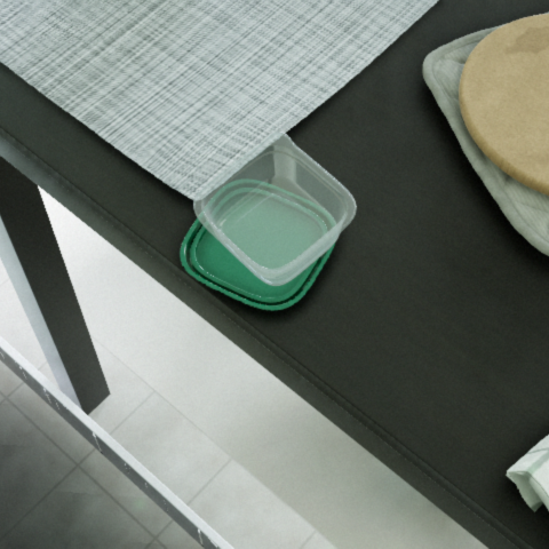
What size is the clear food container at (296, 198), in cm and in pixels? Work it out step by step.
Actual size ≈ 8.6 cm
Opposite edges: (232, 164), (322, 255)
Size in the image = √((322 - 232)² + (255 - 164)²) = 128 px
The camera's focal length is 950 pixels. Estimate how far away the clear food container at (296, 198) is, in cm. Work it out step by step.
Depth = focal length · actual size / size in the image = 950 · 8.6 / 128 = 63.8 cm
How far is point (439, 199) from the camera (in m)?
0.678
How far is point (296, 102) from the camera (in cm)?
72.2
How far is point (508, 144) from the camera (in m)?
0.670
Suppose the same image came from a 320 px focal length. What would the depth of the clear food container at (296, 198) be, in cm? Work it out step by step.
Depth = focal length · actual size / size in the image = 320 · 8.6 / 128 = 21.5 cm
